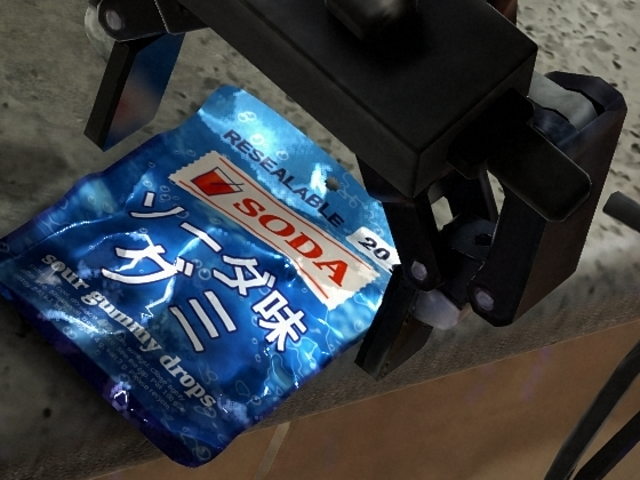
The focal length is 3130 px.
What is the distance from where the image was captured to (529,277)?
2.350ft

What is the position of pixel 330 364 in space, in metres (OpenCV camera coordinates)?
(0.003, 0.032, 0.811)

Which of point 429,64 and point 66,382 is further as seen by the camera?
point 66,382

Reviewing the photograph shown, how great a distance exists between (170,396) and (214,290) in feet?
0.12

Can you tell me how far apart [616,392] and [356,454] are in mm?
302

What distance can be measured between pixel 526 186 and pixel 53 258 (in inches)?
8.39

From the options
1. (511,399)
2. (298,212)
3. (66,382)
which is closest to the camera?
(66,382)

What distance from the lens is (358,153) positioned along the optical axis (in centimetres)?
60.9

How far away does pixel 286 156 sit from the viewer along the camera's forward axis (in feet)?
2.75

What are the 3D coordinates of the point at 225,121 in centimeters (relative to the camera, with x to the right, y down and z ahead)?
(-2.5, -3.2, 84.1)

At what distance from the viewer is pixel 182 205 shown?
80.8 cm

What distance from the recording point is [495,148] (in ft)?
1.98

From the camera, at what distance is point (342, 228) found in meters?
0.83

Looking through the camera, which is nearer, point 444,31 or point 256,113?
point 444,31

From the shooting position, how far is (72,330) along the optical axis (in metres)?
0.77

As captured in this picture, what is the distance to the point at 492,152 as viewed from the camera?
1.975 ft

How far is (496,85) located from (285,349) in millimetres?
206

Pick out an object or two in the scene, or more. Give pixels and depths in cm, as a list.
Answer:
- blue sachet (190, 305): 78.5 cm
